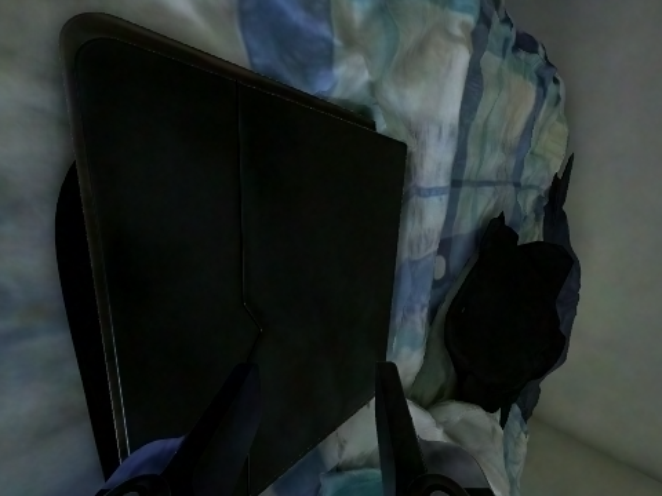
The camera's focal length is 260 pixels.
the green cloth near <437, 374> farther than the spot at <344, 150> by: 148 millimeters
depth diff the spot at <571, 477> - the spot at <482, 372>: 588 millimeters
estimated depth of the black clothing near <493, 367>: 349 millimeters
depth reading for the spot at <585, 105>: 784 millimeters
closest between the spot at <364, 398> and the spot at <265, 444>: the spot at <265, 444>
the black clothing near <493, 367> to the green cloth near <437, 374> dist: 84 millimeters
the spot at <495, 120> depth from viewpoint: 382 millimeters
